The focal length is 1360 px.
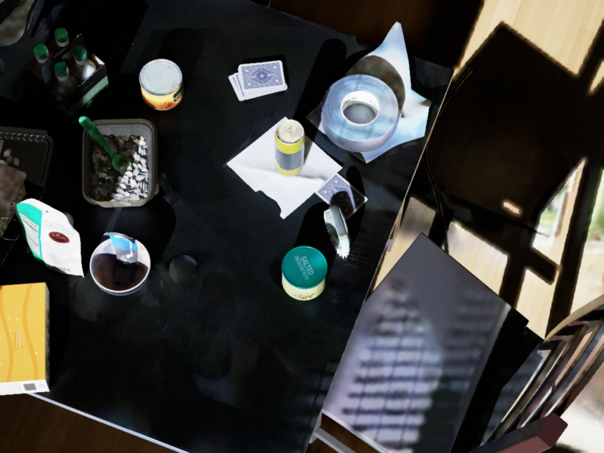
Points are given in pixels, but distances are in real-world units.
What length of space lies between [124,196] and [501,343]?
2.820 ft

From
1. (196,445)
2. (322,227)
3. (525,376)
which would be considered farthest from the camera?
(525,376)

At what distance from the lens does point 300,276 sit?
2.558m

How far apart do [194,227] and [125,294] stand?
0.206m

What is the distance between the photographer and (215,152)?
8.978ft

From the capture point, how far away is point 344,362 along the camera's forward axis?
2.864 metres

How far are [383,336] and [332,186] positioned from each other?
0.380 m

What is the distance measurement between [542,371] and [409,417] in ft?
0.966

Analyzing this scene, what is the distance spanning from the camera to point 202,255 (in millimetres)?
2645

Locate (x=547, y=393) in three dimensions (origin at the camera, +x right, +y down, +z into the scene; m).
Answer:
(0.557, 0.379, 3.092)

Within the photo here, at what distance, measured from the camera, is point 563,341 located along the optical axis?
274.7 centimetres

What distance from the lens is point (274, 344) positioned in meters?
2.572

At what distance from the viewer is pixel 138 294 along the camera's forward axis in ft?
8.560

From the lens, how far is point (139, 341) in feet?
8.431

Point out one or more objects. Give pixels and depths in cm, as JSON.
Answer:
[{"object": "tall drink can", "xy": [286, 134], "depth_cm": 259.4}, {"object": "paper napkin", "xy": [256, 167], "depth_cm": 271.9}]

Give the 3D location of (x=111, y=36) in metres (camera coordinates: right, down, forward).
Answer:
(-0.397, -0.397, 2.843)

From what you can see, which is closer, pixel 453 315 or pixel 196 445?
pixel 196 445

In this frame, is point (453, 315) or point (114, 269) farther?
point (453, 315)
